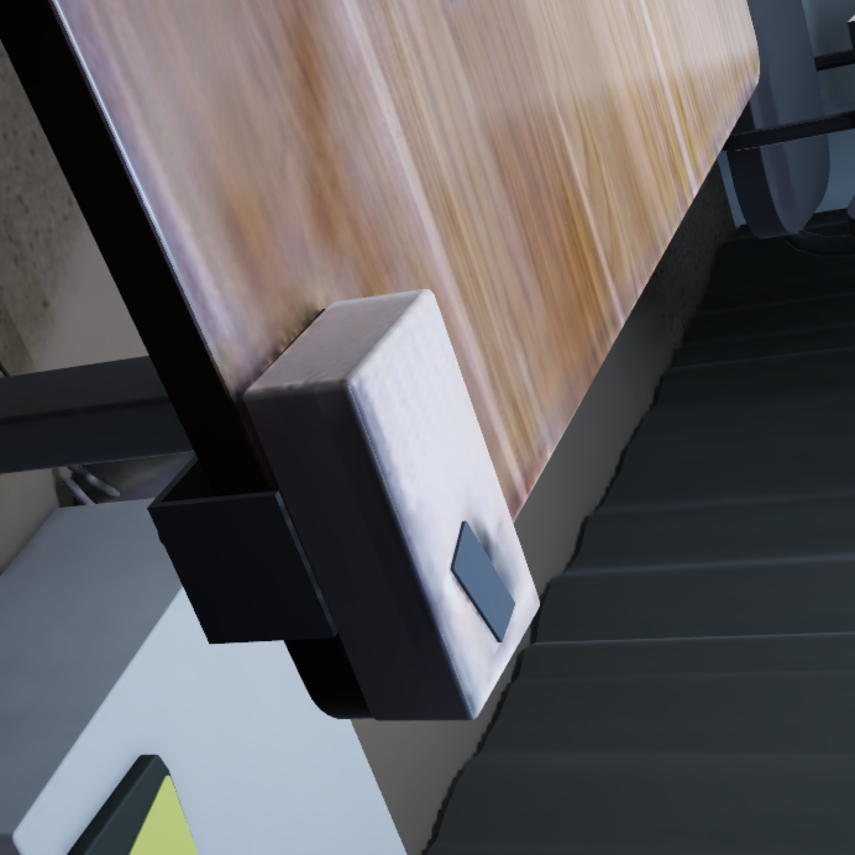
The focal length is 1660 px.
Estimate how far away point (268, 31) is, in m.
0.602
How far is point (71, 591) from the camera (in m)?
1.601
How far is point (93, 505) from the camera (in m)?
1.737
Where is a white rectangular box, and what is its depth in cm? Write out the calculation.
Location: (368, 376)
Edge pixels: (325, 308), (467, 720)
Size in pixels = √((467 - 325)² + (720 - 308)²) = 436 px
Real size ≈ 15.4 cm
Depth = focal length × real size / size in pixels = 1660 × 15.4 / 436 = 58.6 cm
